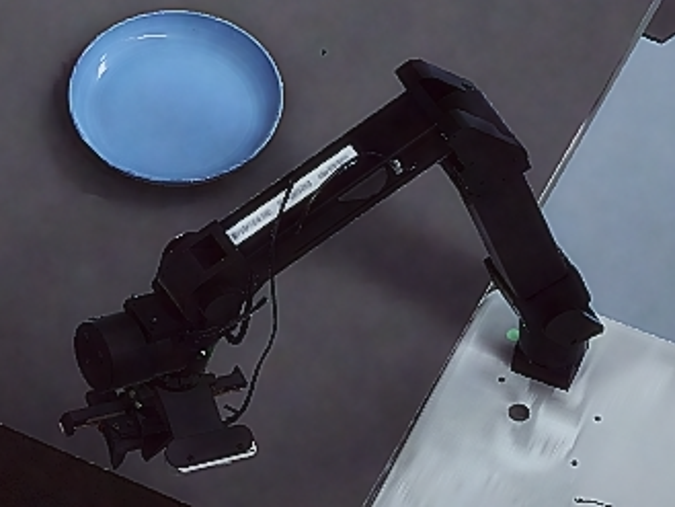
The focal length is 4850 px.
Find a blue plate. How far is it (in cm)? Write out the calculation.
Position in the image: (206, 83)
Endpoints: (68, 98), (282, 98)
Span in the image = 282 − 68 = 214 px
Real span ≈ 19.8 cm
Distance from the camera = focal length × real span / span in the image = 4850 × 19.8 / 214 = 448.7 cm
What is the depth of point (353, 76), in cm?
451.6
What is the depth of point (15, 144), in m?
4.467
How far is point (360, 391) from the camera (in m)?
4.293
